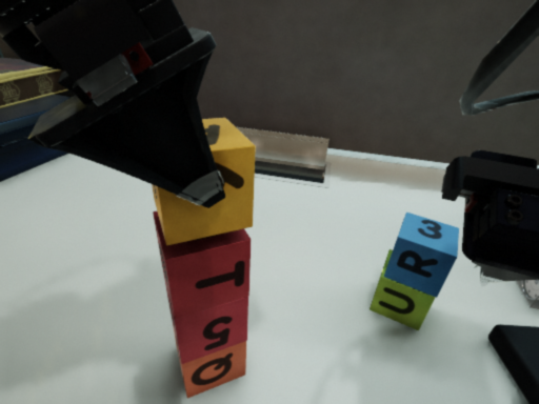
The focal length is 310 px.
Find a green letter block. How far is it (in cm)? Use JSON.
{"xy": [416, 308], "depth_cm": 30.3}
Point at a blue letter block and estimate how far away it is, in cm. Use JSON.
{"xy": [422, 270], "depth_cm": 28.3}
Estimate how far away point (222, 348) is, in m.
0.231
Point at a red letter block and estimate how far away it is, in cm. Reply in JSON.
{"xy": [226, 318], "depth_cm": 21.5}
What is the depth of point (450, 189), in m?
0.126
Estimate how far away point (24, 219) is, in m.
0.433
